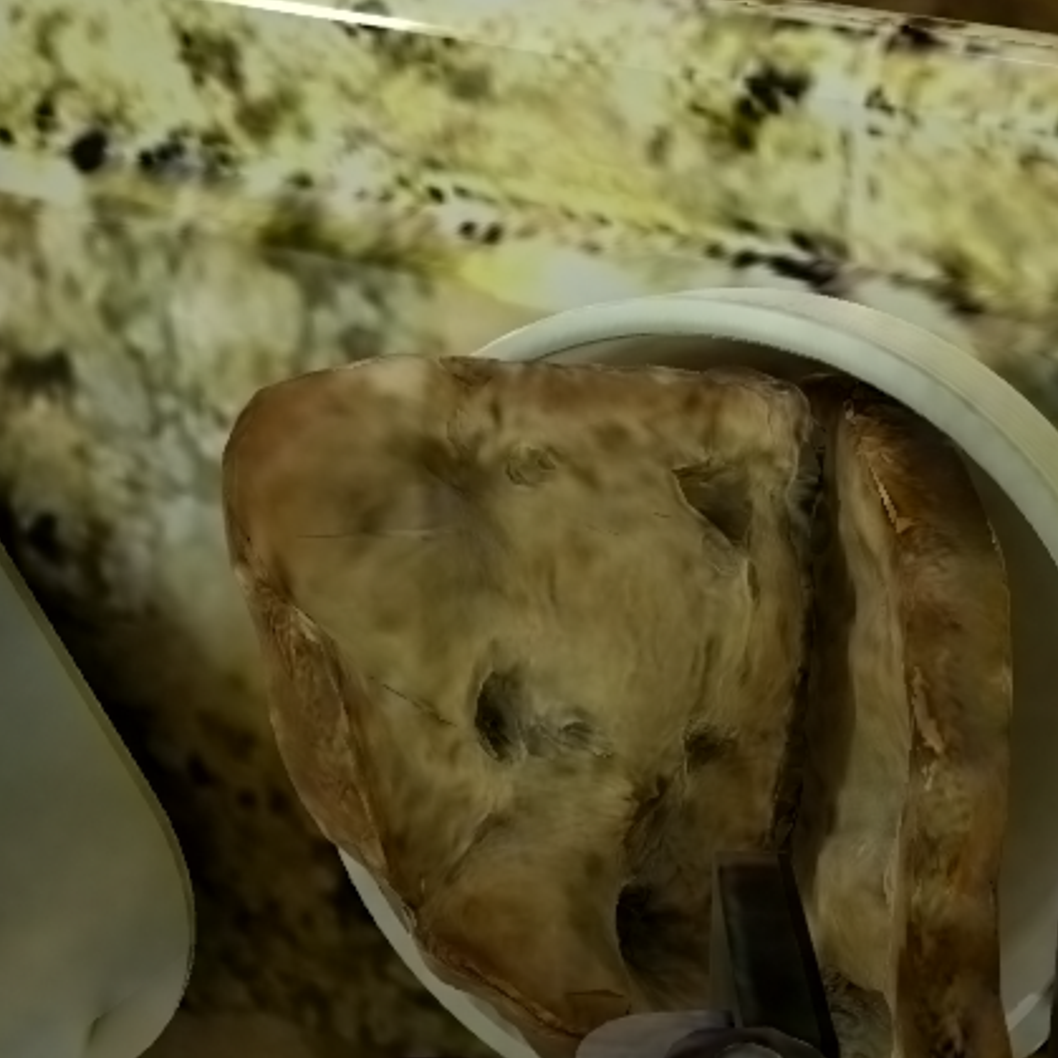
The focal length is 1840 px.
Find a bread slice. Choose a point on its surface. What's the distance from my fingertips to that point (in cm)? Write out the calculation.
Where the fingertips would meet: at (921, 957), depth: about 16.9 cm
Bread slice: at (561, 816), depth: about 19.8 cm
Ahead = object depth - fingertip depth = 19.8 - 16.9 = 2.9 cm
Right of the fingertips: about -3.3 cm
Down from the fingertips: about -1.1 cm
Straight-line distance = sqrt(ahead^2 + right^2 + down^2) = sqrt(2.9^2 + (-3.3)^2 + (-1.1)^2) = 4.5 cm
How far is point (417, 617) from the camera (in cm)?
18.7
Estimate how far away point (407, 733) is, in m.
0.190
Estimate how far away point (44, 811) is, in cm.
29.0
